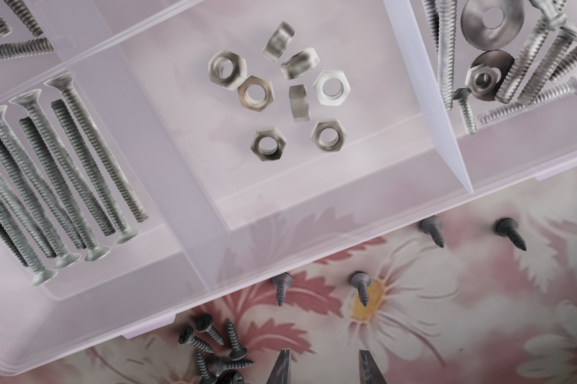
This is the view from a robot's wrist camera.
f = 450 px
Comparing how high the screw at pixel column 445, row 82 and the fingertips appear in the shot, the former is higher.
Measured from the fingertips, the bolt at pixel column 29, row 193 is 11 centimeters away.
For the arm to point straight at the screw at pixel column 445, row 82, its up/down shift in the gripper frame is 7 centimeters up.
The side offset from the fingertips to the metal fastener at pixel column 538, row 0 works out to 6 centimeters to the right.
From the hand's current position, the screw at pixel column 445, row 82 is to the right.
